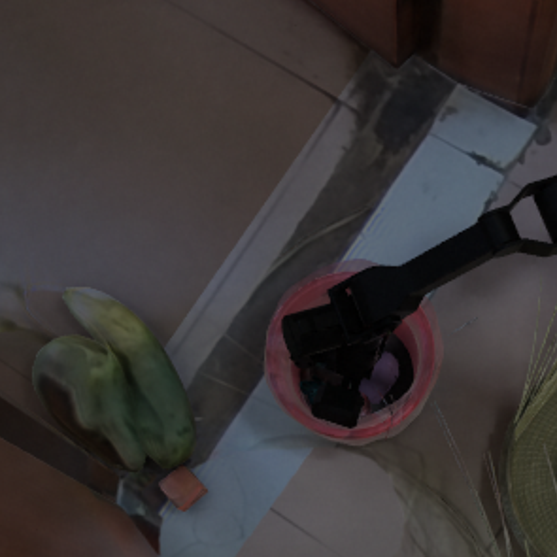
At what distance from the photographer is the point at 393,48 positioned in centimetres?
215.0

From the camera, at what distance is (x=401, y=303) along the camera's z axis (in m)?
1.768

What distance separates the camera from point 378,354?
1941mm

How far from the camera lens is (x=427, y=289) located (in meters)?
1.772

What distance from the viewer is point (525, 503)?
1996 mm

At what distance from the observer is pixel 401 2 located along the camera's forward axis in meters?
2.004

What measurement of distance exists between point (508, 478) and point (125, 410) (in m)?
0.540

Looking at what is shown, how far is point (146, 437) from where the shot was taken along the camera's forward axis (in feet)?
6.689

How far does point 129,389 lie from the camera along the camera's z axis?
207.0 cm

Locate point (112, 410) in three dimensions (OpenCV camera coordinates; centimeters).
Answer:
(-23.5, 18.7, 205.1)

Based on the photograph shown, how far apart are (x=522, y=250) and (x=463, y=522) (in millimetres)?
492

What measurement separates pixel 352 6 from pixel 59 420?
73.6 centimetres

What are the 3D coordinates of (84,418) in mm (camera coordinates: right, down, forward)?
(-276, 198, 2051)
